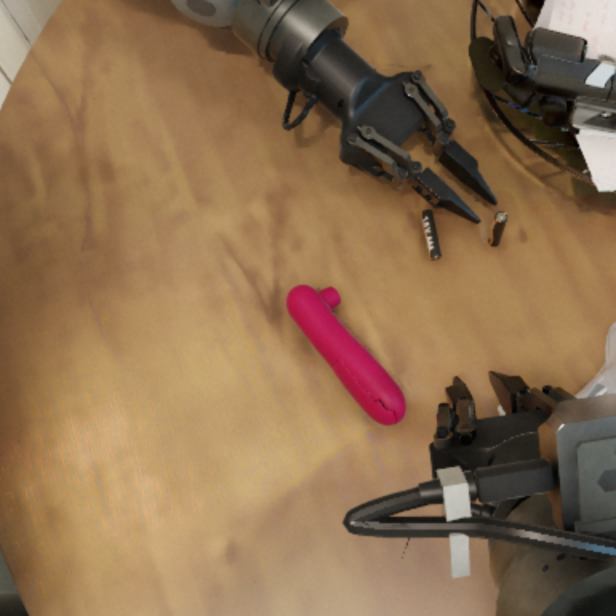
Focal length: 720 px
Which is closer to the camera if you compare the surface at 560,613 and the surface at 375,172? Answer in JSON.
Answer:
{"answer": "surface at 560,613"}
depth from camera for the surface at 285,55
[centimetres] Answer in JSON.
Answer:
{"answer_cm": 55.9}
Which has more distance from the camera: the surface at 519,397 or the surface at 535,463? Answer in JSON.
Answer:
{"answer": "surface at 519,397"}
